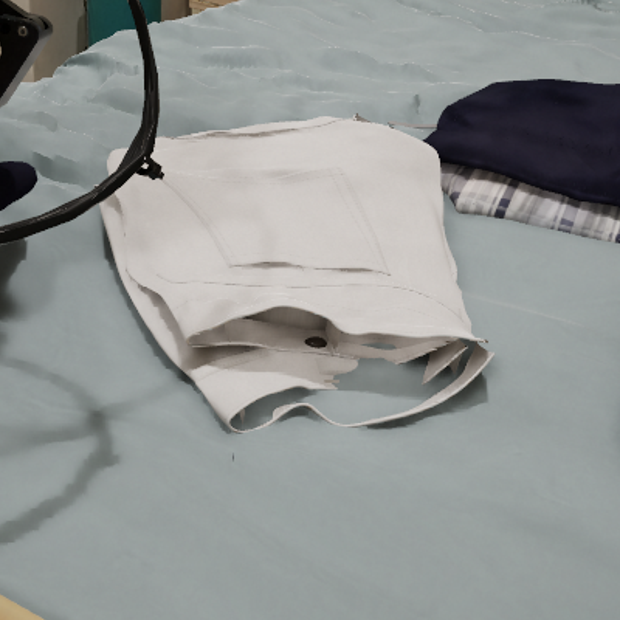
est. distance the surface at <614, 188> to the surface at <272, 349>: 35.5 cm
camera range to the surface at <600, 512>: 50.0 cm
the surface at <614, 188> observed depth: 78.4 cm
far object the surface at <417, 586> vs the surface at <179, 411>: The surface at <179, 411>
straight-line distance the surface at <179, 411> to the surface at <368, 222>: 25.7 cm
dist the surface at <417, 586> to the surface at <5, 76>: 33.8 cm
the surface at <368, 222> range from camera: 73.3 cm
